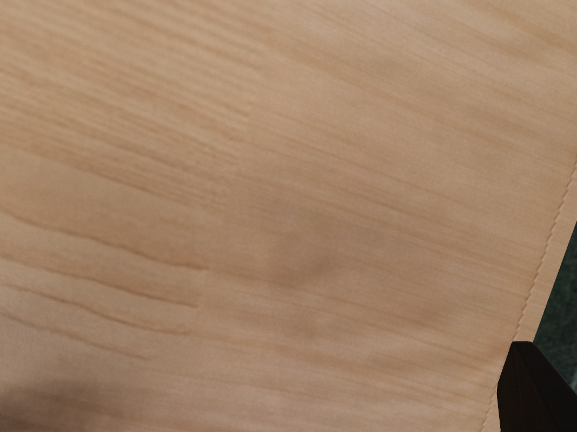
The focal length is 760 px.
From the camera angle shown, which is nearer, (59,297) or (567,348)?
(59,297)

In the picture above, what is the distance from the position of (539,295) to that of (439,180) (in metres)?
0.063

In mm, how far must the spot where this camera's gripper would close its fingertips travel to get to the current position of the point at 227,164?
123

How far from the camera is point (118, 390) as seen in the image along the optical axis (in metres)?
0.235

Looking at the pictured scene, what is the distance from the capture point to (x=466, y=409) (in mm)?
281

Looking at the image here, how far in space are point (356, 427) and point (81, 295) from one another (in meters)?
0.106

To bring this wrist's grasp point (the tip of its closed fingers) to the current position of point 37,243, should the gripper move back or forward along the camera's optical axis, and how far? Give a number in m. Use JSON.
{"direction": "forward", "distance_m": 0.100}

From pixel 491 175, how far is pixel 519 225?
23 millimetres

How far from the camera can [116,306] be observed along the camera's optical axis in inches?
9.12

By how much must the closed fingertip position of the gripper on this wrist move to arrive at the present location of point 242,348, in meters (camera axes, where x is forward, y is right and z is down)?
(0.126, -0.007, 0.020)

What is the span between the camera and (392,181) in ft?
0.847

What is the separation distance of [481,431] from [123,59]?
0.184m

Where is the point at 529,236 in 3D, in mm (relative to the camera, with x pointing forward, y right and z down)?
(280, 89, 8)

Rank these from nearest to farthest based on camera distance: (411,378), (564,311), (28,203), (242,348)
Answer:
(28,203)
(242,348)
(411,378)
(564,311)

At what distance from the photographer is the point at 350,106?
249 mm

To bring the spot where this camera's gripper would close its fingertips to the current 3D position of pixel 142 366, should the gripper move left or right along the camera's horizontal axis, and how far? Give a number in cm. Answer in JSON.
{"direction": "left", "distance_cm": 3.7}

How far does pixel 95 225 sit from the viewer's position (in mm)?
226

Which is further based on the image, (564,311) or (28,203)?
(564,311)

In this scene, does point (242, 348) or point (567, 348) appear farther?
point (567, 348)

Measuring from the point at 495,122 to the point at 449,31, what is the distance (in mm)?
36

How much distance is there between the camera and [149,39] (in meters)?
0.225

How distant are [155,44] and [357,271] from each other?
9.9 centimetres

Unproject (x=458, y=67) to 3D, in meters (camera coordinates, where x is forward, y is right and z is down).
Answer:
(0.261, 0.058, -0.051)

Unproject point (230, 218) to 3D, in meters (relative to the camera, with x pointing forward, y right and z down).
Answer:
(0.240, -0.018, 0.001)

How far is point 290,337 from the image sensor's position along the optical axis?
0.253 meters

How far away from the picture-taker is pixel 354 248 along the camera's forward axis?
0.842ft

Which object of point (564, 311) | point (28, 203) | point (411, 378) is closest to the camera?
point (28, 203)
